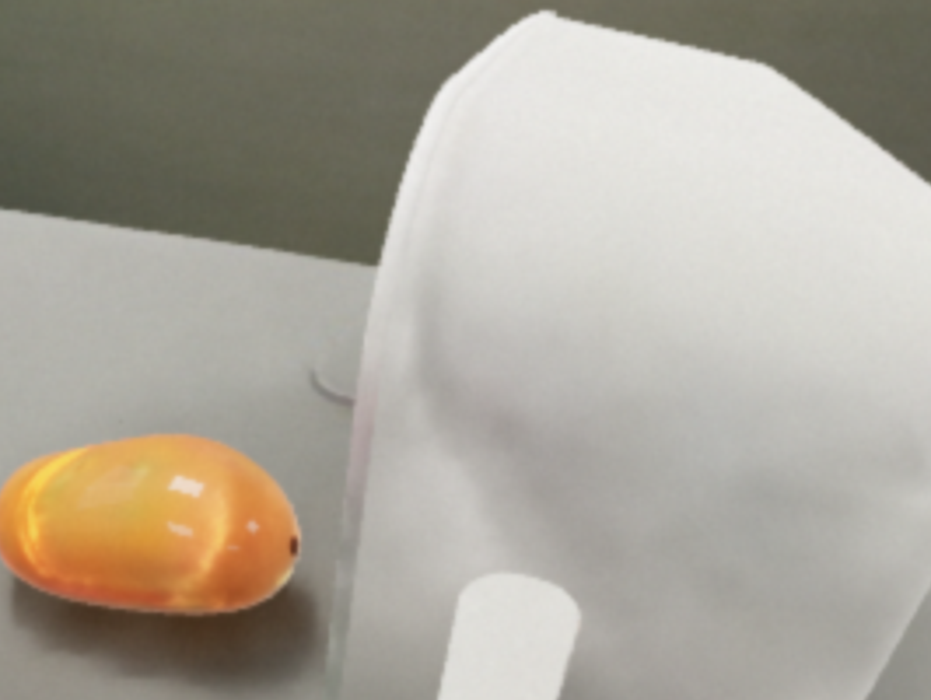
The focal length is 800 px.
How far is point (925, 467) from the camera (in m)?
0.11
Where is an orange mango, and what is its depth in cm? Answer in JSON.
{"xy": [138, 533], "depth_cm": 25.8}
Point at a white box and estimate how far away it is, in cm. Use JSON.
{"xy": [593, 568], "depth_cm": 12.2}
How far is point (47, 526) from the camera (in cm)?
26.7
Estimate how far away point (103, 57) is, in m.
1.25
